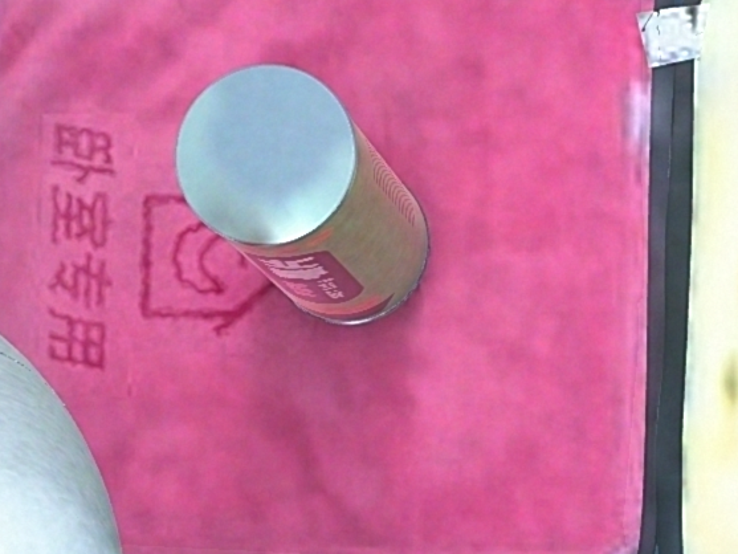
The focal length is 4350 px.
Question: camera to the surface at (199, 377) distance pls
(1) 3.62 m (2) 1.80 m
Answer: (2)

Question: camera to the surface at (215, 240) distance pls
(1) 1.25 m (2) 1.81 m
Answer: (2)

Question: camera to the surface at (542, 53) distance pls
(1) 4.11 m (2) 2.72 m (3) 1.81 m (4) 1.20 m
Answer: (3)

